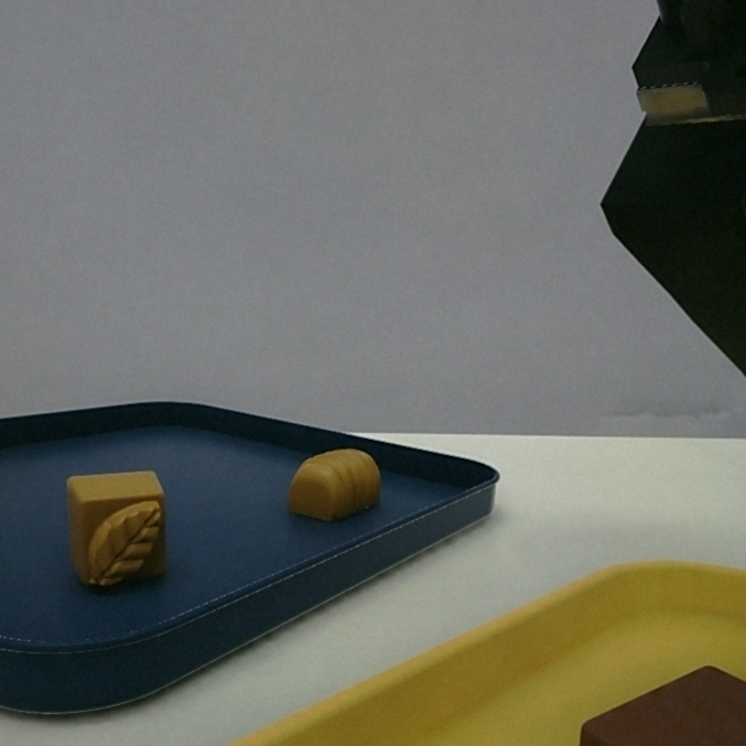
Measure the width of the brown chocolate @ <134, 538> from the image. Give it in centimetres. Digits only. 2.3
